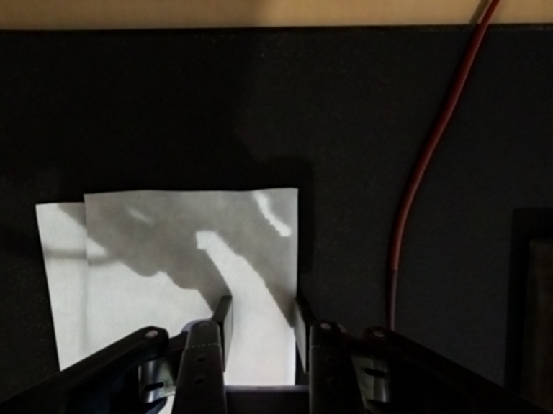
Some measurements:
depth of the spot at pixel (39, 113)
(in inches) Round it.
Around 5 in.
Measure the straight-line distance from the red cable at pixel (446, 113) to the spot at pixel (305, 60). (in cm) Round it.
roughly 8 cm
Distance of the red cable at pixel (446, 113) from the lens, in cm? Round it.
Estimated at 13 cm.
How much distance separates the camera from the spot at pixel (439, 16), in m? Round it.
About 0.13 m from the camera.
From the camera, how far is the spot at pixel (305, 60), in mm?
Approximately 129 mm.
